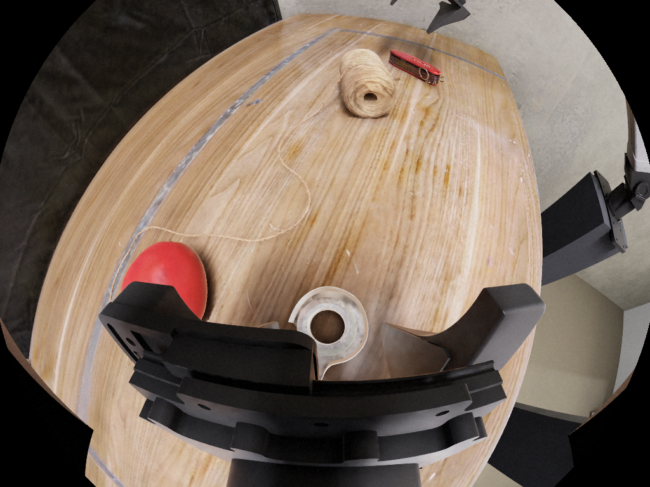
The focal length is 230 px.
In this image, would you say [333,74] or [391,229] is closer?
[391,229]

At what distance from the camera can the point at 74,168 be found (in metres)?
0.228

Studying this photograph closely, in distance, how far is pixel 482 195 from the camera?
22.0 centimetres

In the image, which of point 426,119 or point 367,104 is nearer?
point 367,104

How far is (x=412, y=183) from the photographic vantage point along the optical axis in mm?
228

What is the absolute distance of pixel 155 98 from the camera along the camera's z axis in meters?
0.343

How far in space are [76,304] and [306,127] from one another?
0.425 metres

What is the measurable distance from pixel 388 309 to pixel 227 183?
8.34 inches

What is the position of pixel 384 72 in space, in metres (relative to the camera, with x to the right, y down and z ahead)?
(0.070, -0.203, 0.215)

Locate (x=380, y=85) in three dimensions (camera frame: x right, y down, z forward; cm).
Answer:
(6.4, -18.4, 21.9)

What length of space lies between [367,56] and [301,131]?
142mm

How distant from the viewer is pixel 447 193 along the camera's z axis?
22.2 cm

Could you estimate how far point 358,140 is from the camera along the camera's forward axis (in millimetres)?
254

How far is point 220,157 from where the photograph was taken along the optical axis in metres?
0.256

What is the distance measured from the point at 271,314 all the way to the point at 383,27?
30.92 inches

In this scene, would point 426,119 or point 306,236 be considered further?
point 426,119

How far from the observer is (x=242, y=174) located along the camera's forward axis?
24.2 centimetres
